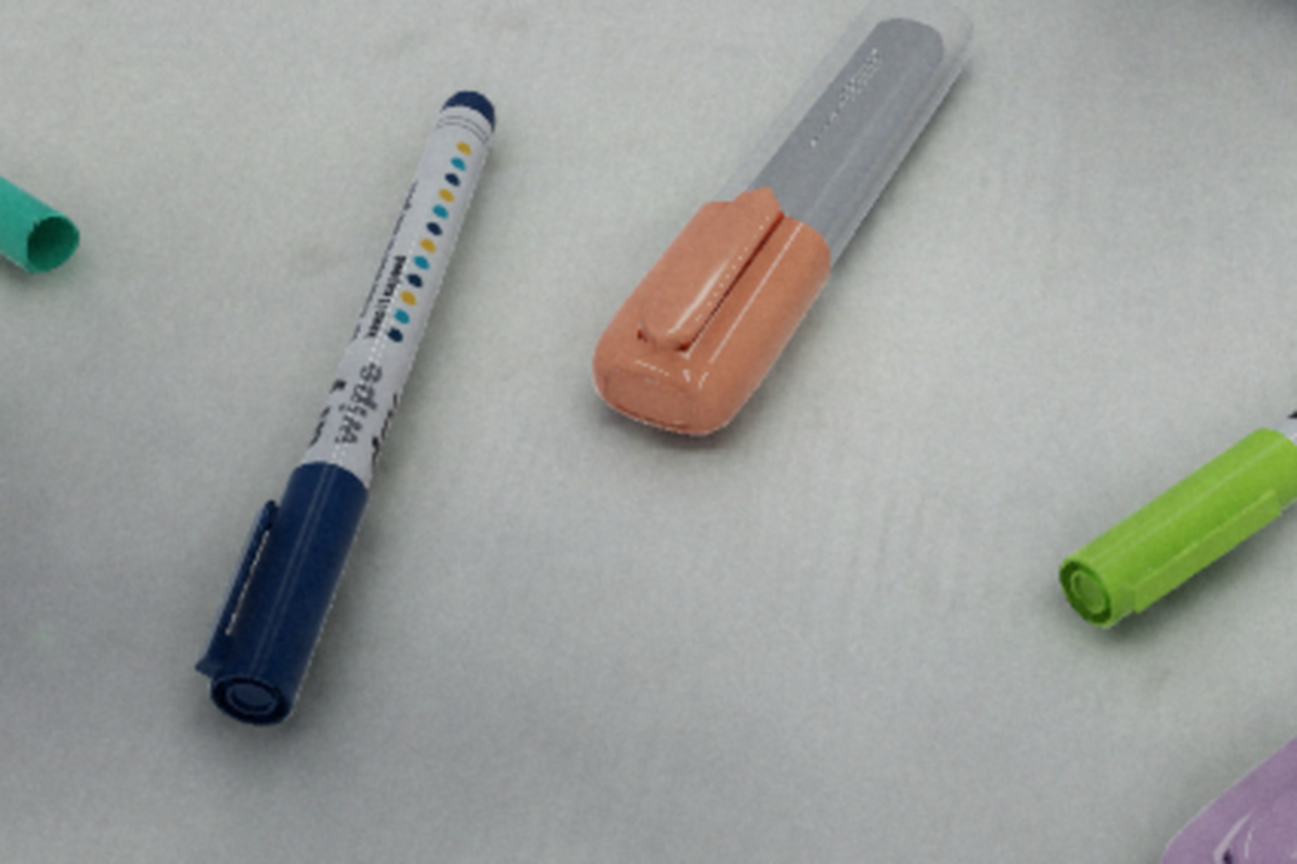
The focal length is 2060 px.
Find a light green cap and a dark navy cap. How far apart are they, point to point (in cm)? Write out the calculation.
Light green cap: pixel (1255, 499), depth ≈ 31.0 cm
Dark navy cap: pixel (337, 502), depth ≈ 31.3 cm
Offset in the image plane ≈ 13.9 cm
Depth offset = 31.3 − 31.0 = 0.3 cm
Total distance = √(offset in the image plane² + depth offset²) = √(13.9² + 0.3²) = 13.9 cm
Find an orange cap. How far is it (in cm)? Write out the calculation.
Position in the image: (703, 370)
Edge pixels: (653, 268), (771, 363)
Apparent size = √((771 − 653)² + (363 − 268)²) = 151 px
Physical size ≈ 2.6 cm
Distance from the camera = focal length × physical size ÷ apparent size = 2060 × 2.6 ÷ 151 = 35.5 cm
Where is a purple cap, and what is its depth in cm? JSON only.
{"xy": [1292, 844], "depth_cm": 25.9}
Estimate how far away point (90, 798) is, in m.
0.29
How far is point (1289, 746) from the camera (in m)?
0.28
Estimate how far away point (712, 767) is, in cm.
29.3
